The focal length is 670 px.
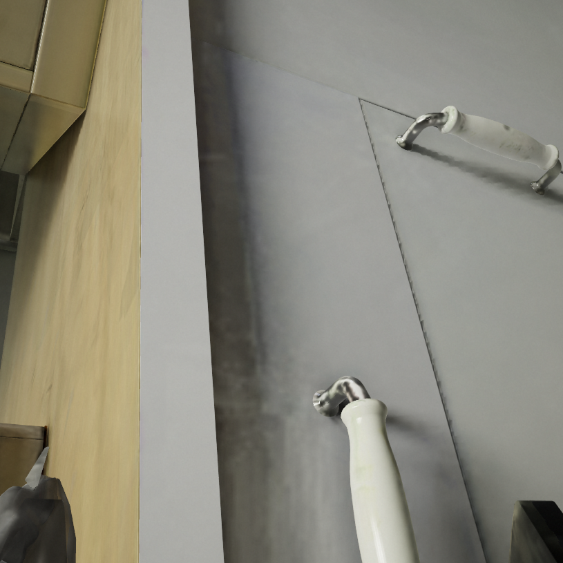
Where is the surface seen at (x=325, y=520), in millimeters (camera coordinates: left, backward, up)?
(-17, -254, -92)

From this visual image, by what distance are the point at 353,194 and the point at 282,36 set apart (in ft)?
0.475

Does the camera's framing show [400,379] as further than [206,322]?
Yes

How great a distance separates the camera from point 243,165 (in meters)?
0.358

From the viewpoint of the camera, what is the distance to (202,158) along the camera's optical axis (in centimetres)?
34.6

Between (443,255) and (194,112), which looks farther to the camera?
(443,255)

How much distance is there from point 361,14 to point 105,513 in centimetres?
44.3

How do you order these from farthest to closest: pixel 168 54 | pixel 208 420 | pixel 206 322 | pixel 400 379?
pixel 168 54 → pixel 400 379 → pixel 206 322 → pixel 208 420

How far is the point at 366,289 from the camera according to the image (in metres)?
0.344

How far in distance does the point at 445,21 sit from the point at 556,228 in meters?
0.245

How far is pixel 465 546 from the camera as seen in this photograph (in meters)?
0.276

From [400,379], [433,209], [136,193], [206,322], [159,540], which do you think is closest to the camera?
[159,540]

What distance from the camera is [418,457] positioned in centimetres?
29.3

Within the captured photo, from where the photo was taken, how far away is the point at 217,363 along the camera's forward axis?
0.275 meters

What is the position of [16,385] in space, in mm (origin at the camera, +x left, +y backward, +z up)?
(252, -639, -99)

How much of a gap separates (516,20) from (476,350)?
49.3 centimetres

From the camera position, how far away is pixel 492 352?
36.3cm

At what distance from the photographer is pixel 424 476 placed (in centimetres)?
28.8

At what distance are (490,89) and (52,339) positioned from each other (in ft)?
1.343

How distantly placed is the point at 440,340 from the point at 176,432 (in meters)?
0.173

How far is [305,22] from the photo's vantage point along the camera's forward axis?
0.490 metres

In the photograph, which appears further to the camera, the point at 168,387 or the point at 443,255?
the point at 443,255

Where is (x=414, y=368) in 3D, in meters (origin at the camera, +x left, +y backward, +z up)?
(-0.065, -0.325, -0.043)
